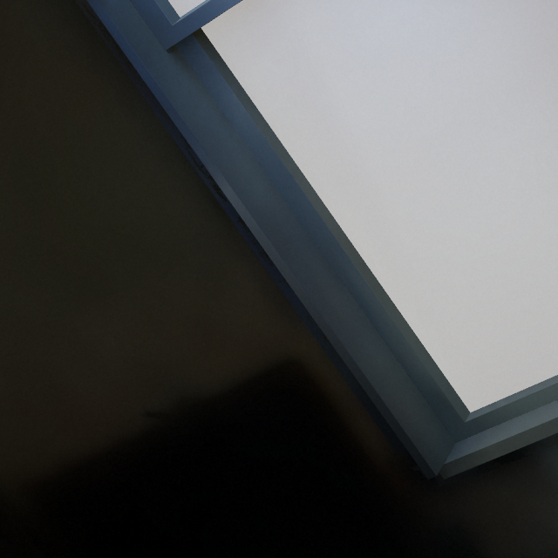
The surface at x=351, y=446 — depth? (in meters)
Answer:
3.46
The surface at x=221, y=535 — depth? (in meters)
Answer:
3.70
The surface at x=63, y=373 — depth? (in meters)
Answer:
3.66
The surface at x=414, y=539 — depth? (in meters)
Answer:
3.51
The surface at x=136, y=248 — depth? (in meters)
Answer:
3.44
